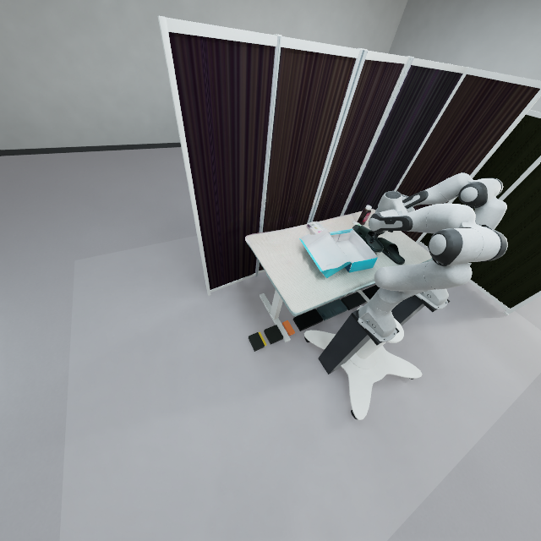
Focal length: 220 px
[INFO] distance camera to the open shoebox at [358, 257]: 162 cm
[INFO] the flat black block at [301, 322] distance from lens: 198 cm
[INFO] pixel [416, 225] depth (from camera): 86 cm
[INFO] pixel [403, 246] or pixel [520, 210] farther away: Pixel [520, 210]
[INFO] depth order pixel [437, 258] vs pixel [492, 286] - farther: Pixel [492, 286]
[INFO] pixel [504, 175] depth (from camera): 214 cm
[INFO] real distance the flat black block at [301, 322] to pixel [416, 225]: 132 cm
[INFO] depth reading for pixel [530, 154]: 196 cm
